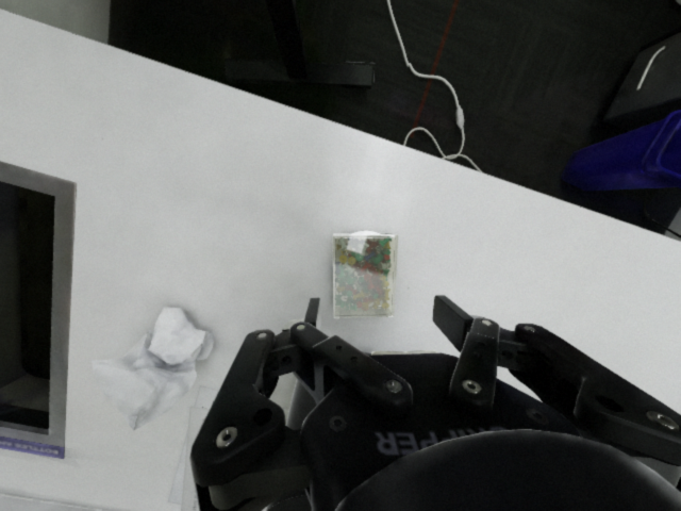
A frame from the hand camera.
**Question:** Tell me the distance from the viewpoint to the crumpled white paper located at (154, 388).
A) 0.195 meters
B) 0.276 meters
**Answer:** A)

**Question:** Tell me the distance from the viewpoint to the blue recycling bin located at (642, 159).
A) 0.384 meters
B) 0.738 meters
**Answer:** B)

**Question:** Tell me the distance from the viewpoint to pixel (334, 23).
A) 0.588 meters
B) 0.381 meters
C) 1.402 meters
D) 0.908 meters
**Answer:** D)

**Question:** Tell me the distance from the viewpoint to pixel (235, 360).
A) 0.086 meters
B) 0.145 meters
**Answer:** A)

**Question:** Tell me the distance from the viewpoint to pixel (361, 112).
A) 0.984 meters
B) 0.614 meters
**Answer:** A)

